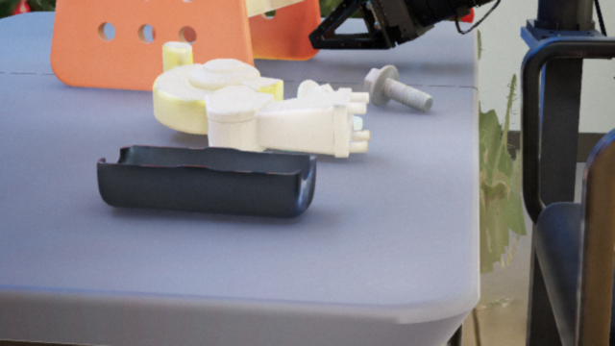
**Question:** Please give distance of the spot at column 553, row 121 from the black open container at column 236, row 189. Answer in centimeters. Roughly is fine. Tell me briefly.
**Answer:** approx 91 cm

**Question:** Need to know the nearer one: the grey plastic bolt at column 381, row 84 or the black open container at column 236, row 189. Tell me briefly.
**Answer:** The black open container sits closer.

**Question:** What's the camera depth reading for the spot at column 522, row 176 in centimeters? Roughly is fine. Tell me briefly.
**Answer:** 137 cm from the camera.

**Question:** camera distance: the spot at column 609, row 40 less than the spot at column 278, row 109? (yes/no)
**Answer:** No

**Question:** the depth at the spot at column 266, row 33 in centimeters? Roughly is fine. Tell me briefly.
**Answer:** Close to 126 cm.

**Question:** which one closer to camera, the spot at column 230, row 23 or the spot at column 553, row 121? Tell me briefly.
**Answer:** I'd say the spot at column 230, row 23.

